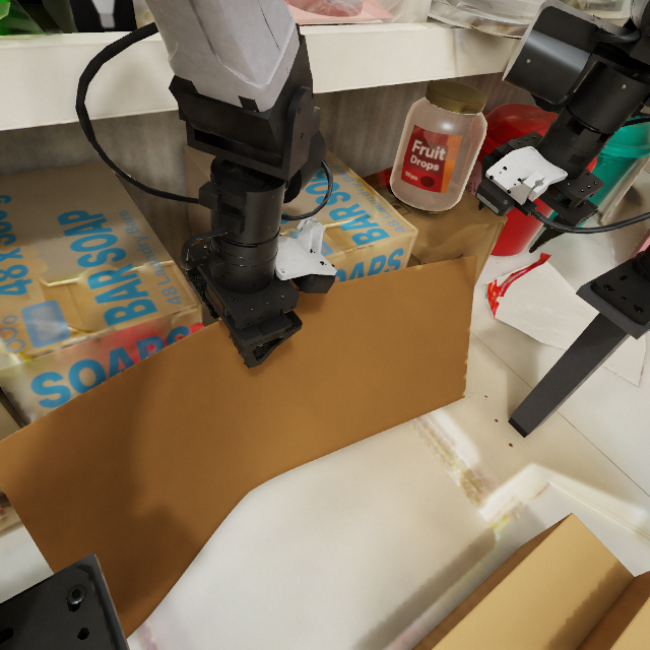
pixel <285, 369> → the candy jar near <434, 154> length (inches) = 18.0
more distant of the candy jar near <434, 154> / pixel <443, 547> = candy jar near <434, 154>
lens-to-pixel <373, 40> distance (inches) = 17.6
